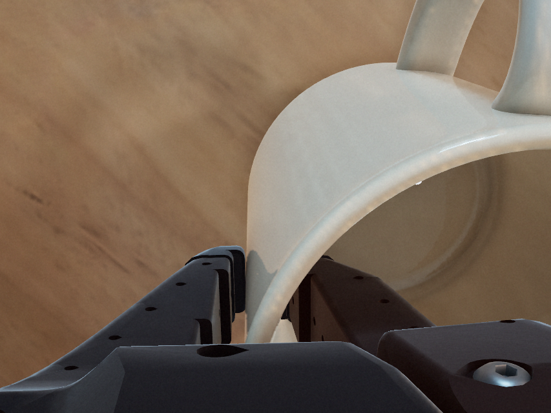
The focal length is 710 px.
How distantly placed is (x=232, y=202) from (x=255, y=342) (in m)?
0.125

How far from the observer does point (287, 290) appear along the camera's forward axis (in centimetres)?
9.1

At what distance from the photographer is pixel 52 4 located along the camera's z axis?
19.6 centimetres

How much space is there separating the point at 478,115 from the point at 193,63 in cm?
11.7

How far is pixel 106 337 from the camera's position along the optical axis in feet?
0.309

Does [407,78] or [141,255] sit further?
[141,255]

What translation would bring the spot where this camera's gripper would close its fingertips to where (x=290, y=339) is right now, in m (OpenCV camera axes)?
(-0.004, 0.017, 0.014)

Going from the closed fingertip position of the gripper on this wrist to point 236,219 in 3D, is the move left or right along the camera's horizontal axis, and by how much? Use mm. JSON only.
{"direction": "left", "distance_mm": 20}

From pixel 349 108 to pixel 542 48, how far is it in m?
0.044

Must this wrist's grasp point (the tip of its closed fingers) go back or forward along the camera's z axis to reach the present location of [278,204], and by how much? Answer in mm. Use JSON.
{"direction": "back", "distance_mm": 20}

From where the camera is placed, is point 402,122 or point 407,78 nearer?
point 402,122

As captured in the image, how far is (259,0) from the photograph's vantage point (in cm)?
19.7

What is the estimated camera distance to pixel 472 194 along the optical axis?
0.190 m

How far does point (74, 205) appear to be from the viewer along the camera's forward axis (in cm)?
21.5

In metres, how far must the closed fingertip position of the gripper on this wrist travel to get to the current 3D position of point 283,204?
0.027

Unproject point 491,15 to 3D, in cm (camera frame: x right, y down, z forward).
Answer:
(6.0, -5.3, 20.0)

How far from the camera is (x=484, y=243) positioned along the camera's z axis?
0.625ft

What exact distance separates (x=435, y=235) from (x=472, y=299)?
0.020 metres

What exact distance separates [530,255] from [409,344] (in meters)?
0.113

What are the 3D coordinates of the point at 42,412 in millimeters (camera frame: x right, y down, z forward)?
(-22, 19, 66)

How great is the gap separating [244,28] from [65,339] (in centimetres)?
11.5

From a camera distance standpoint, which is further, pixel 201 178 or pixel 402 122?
pixel 201 178

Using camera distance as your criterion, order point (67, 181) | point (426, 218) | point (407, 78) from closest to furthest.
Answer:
point (407, 78), point (426, 218), point (67, 181)

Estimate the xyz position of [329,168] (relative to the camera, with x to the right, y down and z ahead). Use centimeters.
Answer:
(0.8, -0.6, 10.9)

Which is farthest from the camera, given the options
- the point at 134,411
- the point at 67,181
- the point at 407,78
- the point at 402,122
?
the point at 67,181

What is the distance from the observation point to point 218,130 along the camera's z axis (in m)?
0.209

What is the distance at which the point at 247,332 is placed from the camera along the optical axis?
0.106 meters
